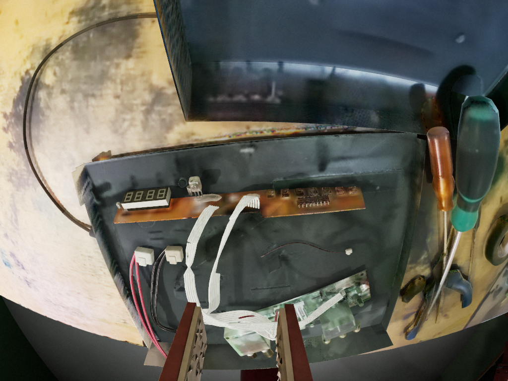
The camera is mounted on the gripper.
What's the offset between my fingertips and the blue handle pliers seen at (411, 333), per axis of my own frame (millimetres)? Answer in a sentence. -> Move 211mm right, 178mm down and 103mm forward.
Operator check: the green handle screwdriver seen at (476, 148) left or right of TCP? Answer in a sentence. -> I'm going with right.
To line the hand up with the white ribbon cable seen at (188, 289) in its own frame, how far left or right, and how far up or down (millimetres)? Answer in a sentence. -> The alignment correction needed for the white ribbon cable seen at (188, 289) in the gripper frame is 32mm left and 15mm down.
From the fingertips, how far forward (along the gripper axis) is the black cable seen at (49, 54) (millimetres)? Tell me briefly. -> Approximately 105mm.
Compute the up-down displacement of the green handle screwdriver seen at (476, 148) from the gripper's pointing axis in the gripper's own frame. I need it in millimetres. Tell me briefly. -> Roughly 67mm up.
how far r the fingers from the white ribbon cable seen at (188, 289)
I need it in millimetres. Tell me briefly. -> 51mm.
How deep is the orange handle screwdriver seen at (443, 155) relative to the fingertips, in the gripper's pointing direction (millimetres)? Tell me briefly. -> 81mm more.
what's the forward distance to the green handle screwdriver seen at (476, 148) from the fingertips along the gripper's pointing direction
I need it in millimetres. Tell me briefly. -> 67mm in the pointing direction.
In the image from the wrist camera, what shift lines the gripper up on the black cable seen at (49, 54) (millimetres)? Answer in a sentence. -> Move 167mm left and 142mm up to align with the black cable seen at (49, 54).
